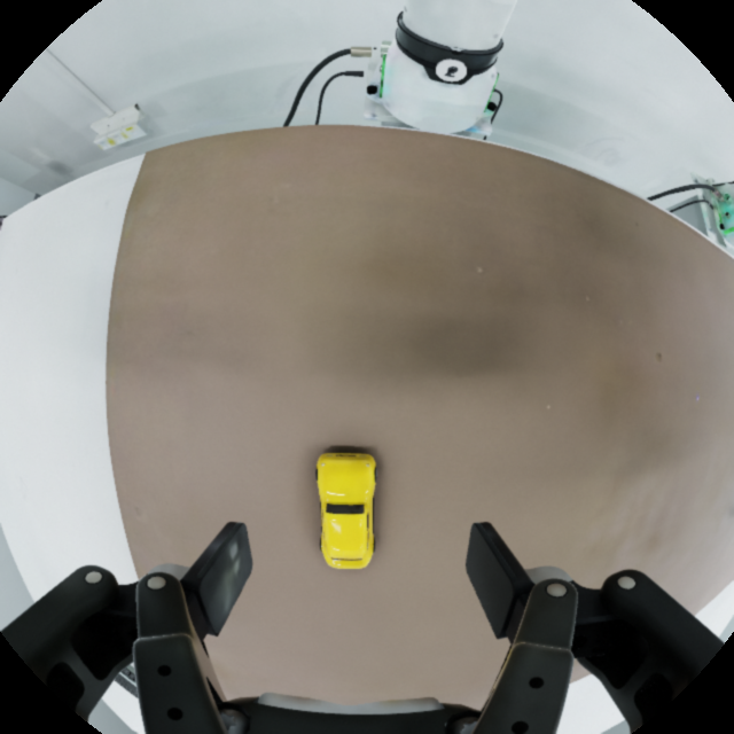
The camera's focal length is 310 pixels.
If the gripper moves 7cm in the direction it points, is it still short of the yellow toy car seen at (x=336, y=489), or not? Yes.
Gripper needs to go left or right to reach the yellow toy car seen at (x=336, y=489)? I'd say left.
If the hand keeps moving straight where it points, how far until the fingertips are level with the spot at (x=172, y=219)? About 13.9cm along the axis.
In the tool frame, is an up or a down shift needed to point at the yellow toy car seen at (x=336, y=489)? Move the gripper down.
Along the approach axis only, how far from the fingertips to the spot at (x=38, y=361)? That'd be 14.0cm.
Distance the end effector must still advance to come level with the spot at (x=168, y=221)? About 13.9cm along the axis.
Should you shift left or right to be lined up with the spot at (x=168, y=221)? Left, as far as I can tell.
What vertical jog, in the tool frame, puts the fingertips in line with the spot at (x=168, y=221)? Move 19.8cm up.
